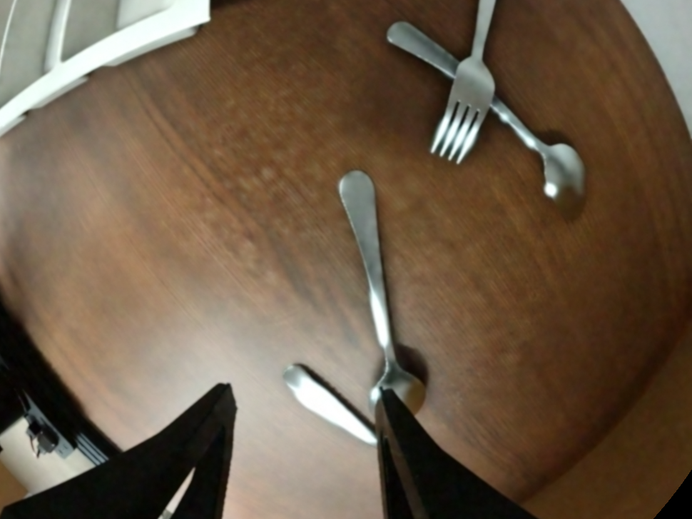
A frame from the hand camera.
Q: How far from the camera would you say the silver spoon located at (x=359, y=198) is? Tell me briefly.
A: Around 0.174m.
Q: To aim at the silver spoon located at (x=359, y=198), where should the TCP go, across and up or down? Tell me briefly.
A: Shift 0.026m to the right and 0.043m up.
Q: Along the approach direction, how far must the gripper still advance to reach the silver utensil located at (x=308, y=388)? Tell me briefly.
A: About 0.079m along the axis.
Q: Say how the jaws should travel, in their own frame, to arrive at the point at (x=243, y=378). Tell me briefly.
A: Shift 0.054m to the left, 0.086m down and 0.087m forward.
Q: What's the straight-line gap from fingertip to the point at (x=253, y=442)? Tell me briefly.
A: Distance is 0.183m.
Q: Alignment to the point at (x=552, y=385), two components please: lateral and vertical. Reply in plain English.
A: Needs 0.208m to the right and 0.113m down to point at the point at (x=552, y=385).
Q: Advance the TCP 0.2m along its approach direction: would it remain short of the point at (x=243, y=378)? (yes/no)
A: no
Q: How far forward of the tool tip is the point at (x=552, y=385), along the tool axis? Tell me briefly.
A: Still 0.071m.
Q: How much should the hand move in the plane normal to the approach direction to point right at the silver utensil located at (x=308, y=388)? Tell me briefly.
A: The gripper should go 0.005m to the left and 0.083m down.
